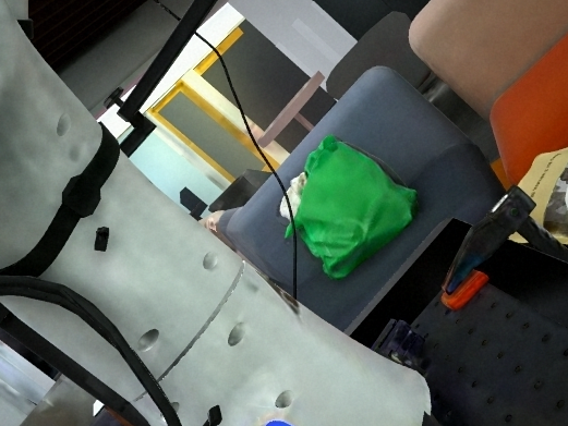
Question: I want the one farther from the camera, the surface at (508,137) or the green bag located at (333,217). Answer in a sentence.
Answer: Seen from the camera, of the surface at (508,137) and the green bag located at (333,217) the further one is the green bag located at (333,217).

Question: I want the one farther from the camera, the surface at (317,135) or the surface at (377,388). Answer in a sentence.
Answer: Seen from the camera, of the surface at (317,135) and the surface at (377,388) the further one is the surface at (317,135).

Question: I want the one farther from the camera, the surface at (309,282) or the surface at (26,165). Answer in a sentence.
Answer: Seen from the camera, of the surface at (309,282) and the surface at (26,165) the further one is the surface at (309,282).

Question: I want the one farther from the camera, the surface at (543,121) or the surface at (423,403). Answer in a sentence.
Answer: Seen from the camera, of the surface at (543,121) and the surface at (423,403) the further one is the surface at (543,121).

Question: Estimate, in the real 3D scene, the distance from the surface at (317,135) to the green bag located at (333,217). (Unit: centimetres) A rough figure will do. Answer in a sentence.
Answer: Measured in 3D, the distance from the surface at (317,135) to the green bag located at (333,217) is 32 centimetres.

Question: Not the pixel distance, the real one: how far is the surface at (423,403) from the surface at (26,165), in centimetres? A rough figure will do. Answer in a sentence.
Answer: The real-world distance between the surface at (423,403) and the surface at (26,165) is approximately 26 centimetres.

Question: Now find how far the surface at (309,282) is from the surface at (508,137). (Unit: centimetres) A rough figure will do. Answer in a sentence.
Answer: Between the surface at (508,137) and the surface at (309,282), the distance is 89 centimetres.

